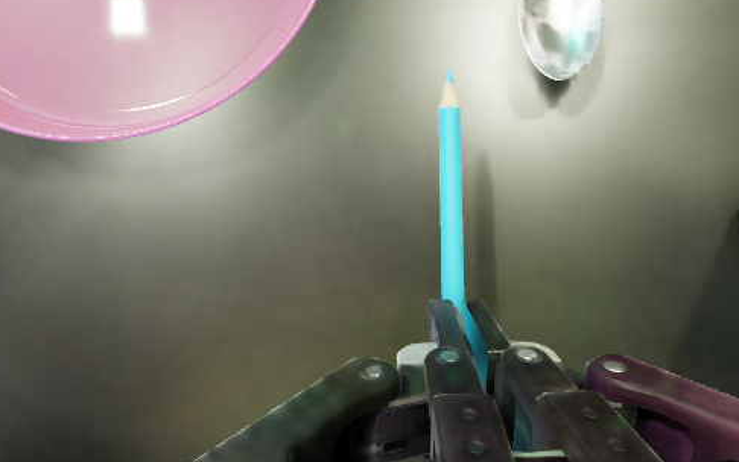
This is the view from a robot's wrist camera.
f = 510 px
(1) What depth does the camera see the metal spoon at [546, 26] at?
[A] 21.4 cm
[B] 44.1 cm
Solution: [A]
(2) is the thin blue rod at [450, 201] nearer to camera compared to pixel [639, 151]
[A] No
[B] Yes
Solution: [B]
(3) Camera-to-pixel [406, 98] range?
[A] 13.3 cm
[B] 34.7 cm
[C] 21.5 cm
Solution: [C]
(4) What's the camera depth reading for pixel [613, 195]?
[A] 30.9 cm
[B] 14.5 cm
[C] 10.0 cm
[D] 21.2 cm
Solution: [D]
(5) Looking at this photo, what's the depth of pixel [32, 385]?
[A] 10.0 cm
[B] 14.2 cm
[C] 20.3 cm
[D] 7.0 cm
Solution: [C]
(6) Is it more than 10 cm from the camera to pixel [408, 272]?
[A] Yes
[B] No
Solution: [A]
